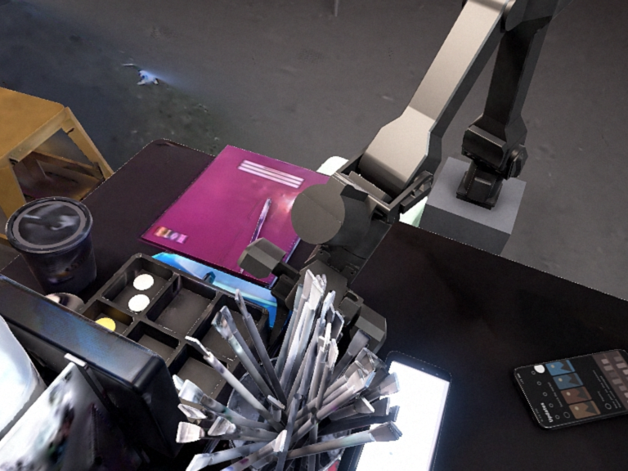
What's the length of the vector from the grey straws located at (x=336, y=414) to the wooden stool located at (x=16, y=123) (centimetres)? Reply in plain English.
Measured point to point, the grey straws located at (x=336, y=414) and the wooden stool located at (x=16, y=123) are 133.4 centimeters apart.
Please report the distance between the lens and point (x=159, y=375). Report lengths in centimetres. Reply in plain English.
The z-distance from the camera to point (x=159, y=375) is 34.8 centimeters.
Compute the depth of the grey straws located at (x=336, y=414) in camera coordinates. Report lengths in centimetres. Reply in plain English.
The camera sees the grey straws located at (x=336, y=414) at a depth of 36.7 centimeters.
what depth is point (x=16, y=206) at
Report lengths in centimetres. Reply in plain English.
In camera coordinates, point (x=16, y=206) has a depth of 128.5 centimeters.
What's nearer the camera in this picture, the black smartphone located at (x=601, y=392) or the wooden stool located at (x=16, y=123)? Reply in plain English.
Of the black smartphone located at (x=601, y=392) and the wooden stool located at (x=16, y=123), the one in front from the camera's view is the black smartphone.
